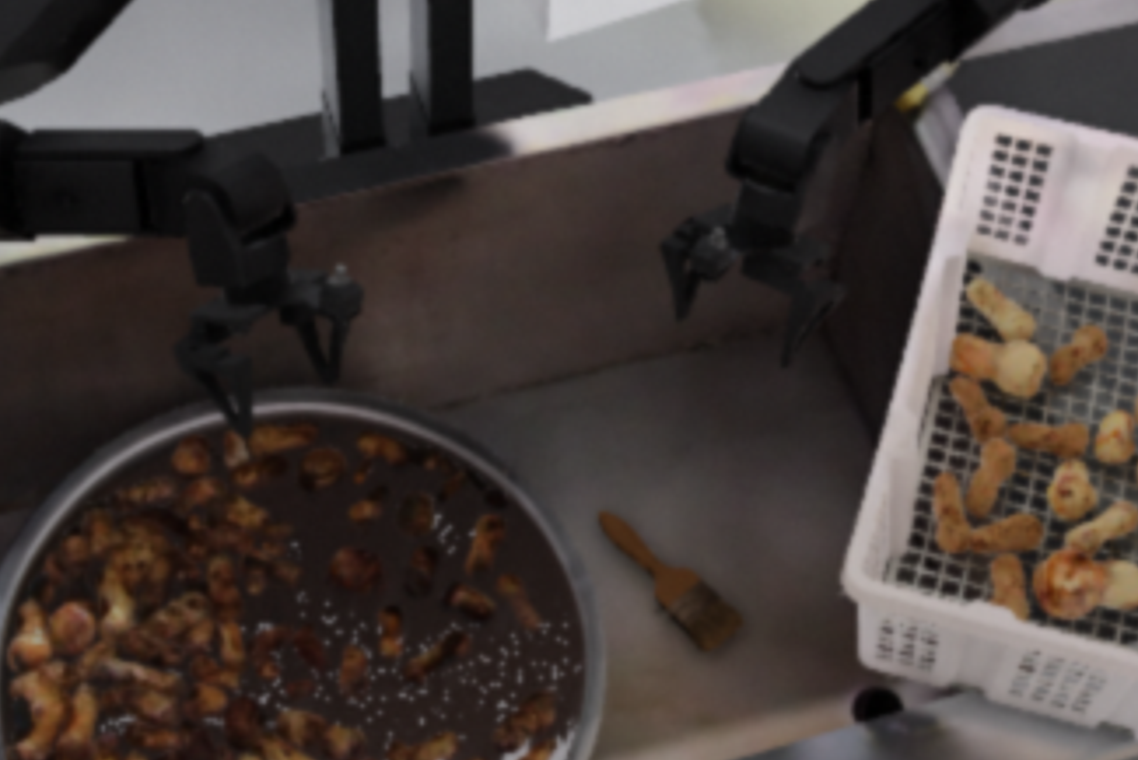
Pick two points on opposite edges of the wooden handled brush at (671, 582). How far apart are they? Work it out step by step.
Real size: about 17.5 cm
Opposite edges: (600, 511), (726, 637)
Apparent size = sqrt((726 - 600)^2 + (637 - 511)^2) = 178 px
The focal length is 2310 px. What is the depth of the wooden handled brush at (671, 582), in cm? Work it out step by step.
Distance = focal length * real size / apparent size = 2310 * 17.5 / 178 = 227.1 cm
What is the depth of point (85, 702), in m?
2.012
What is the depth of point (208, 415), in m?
2.178
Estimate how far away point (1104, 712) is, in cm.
170.7
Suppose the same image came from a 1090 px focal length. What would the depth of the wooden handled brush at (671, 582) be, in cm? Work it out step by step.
Distance = focal length * real size / apparent size = 1090 * 17.5 / 178 = 107.2 cm
